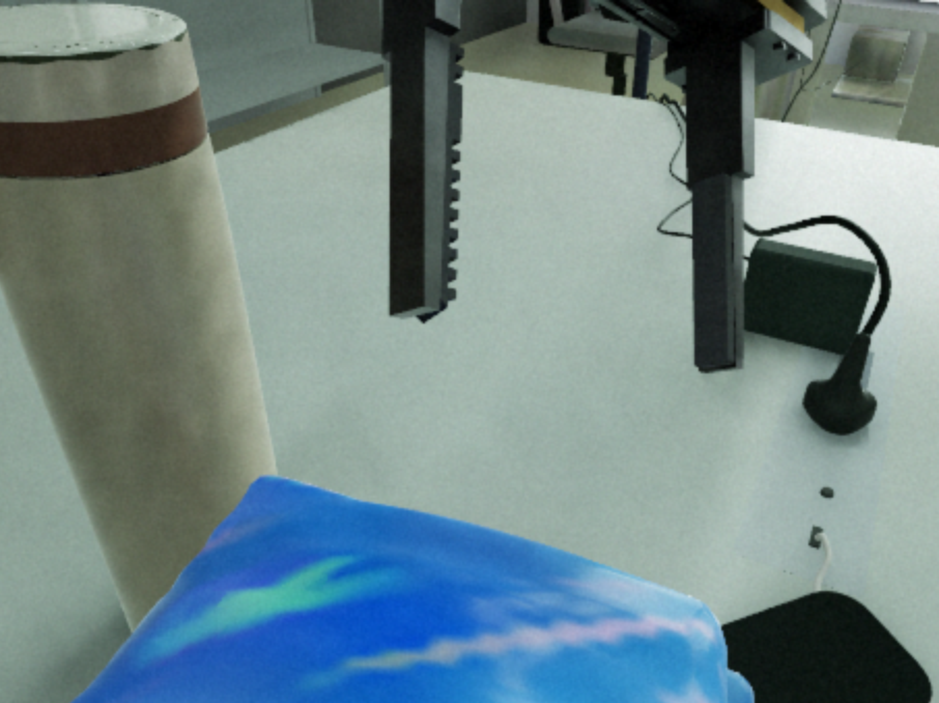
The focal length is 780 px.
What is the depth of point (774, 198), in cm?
73.1
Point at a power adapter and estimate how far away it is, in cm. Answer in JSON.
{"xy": [801, 303], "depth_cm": 49.3}
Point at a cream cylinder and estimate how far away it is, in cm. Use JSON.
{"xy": [52, 75], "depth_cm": 17.6}
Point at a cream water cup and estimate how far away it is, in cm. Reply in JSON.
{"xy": [158, 448], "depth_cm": 23.5}
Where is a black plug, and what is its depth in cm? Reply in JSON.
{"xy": [832, 397], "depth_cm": 43.0}
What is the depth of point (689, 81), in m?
0.236
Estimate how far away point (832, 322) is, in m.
0.491
